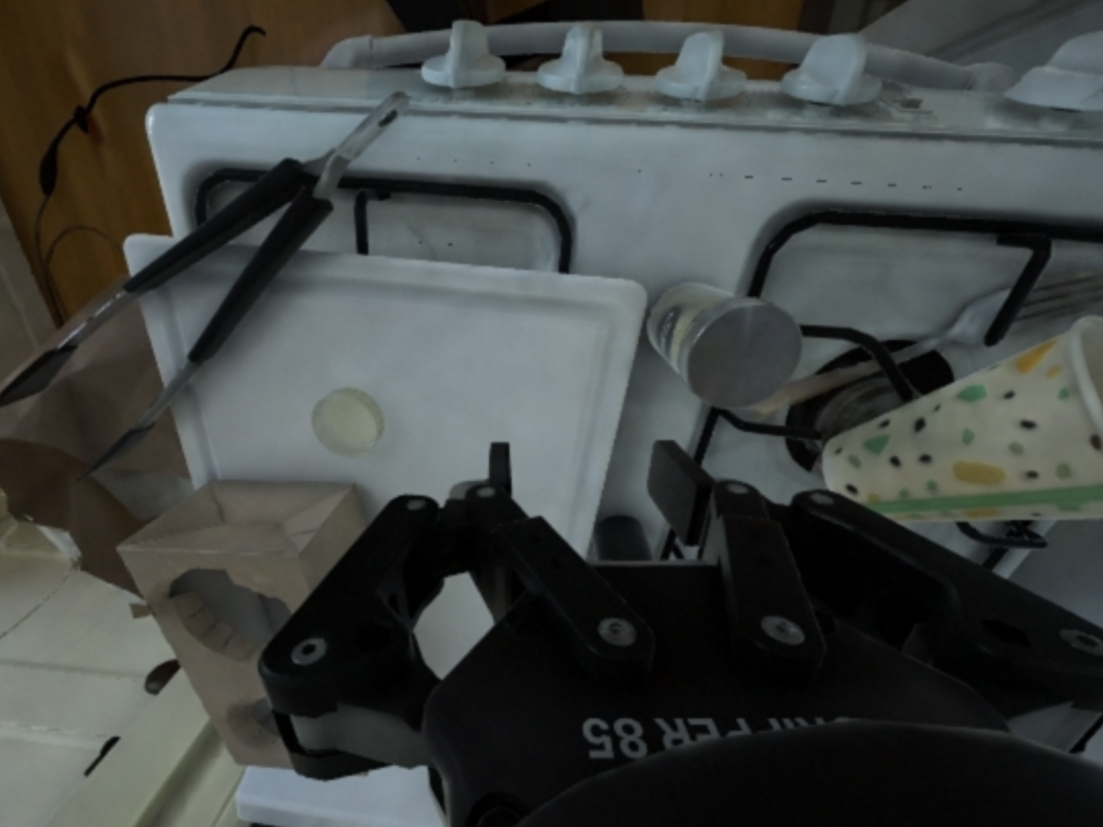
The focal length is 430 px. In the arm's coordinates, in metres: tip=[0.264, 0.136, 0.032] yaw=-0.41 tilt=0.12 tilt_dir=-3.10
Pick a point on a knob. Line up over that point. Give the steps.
Knob: pixel (1067, 82)
Where the gripper would land: (567, 386)
Error right in the picture ~ 0.249 m
Error up in the picture ~ 0.141 m
Picture right, in the arm's axes = (cos(yaw), sin(yaw)) = (cos(-0.41), sin(-0.41)) = (0.917, -0.399)
Picture up, in the arm's axes = (-sin(yaw), cos(yaw)) = (0.399, 0.917)
Move = error right * picture right + error up * picture up = 0.249 * (0.917, -0.399) + 0.141 * (0.399, 0.917) = (0.285, 0.030) m
Target = tip + move = (0.264, 0.136) + (0.285, 0.030) = (0.549, 0.166) m
Distance to move = sqrt(0.285**2 + 0.030**2) = 0.287 m
Lined up to begin with (within 0.02 m)? 0.287 >= 0.02, so no
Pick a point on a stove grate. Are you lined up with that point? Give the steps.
Stove grate: pixel (1020, 293)
Where the gripper would land: (567, 386)
Error right in the picture ~ 0.216 m
Error up in the picture ~ 0.047 m
Picture right, in the arm's axes = (cos(yaw), sin(yaw)) = (cos(-0.41), sin(-0.41)) = (0.917, -0.399)
Picture up, in the arm's axes = (-sin(yaw), cos(yaw)) = (0.399, 0.917)
Move = error right * picture right + error up * picture up = 0.216 * (0.917, -0.399) + 0.047 * (0.399, 0.917) = (0.217, -0.043) m
Target = tip + move = (0.264, 0.136) + (0.217, -0.043) = (0.481, 0.093) m
Distance to move = sqrt(0.217**2 + (-0.043)**2) = 0.221 m
Lined up (within 0.02 m)? 0.221 >= 0.02, so no
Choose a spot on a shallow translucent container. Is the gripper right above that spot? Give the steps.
Shallow translucent container: pixel (355, 422)
Where the gripper would land: (567, 386)
Error right in the picture ~ -0.130 m
Error up in the picture ~ -0.027 m
Picture right, in the arm's axes = (cos(yaw), sin(yaw)) = (cos(-0.41), sin(-0.41)) = (0.917, -0.399)
Picture up, in the arm's axes = (-sin(yaw), cos(yaw)) = (0.399, 0.917)
Move = error right * picture right + error up * picture up = -0.130 * (0.917, -0.399) + (-0.027) * (0.399, 0.917) = (-0.130, 0.027) m
Target = tip + move = (0.264, 0.136) + (-0.130, 0.027) = (0.134, 0.163) m
Distance to move = sqrt((-0.130)**2 + 0.027**2) = 0.133 m
Lined up (within 0.02 m)? 0.133 >= 0.02, so no
